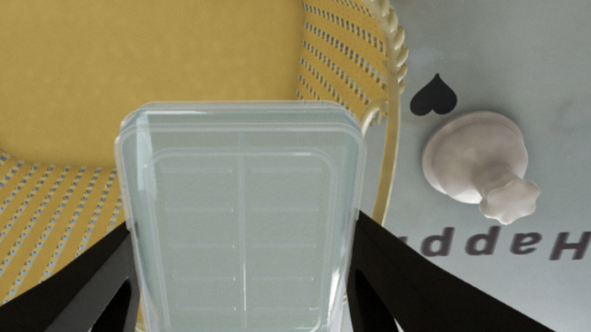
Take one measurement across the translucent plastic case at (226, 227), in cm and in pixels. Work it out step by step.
Real size ≈ 5.3 cm
Edge pixels: (126, 227), (355, 227)
Apparent size = 355 - 126 = 229 px
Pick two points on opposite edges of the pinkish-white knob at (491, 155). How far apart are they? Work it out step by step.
Real size ≈ 4.8 cm
Edge pixels: (466, 202), (511, 120)
Apparent size = sqrt((511 - 466)^2 + (202 - 120)^2) = 94 px
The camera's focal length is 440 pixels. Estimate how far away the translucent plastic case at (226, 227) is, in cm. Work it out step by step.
Distance from the camera = focal length * real size / apparent size = 440 * 5.3 / 229 = 10.2 cm
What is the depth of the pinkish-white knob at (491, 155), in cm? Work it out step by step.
Distance from the camera = focal length * real size / apparent size = 440 * 4.8 / 94 = 22.5 cm
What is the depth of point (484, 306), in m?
0.062
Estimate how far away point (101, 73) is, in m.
0.216
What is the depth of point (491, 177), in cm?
20.6
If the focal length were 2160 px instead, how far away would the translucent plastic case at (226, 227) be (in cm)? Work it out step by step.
Distance from the camera = focal length * real size / apparent size = 2160 * 5.3 / 229 = 50.0 cm
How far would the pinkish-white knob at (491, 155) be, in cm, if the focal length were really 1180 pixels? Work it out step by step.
Distance from the camera = focal length * real size / apparent size = 1180 * 4.8 / 94 = 60.3 cm
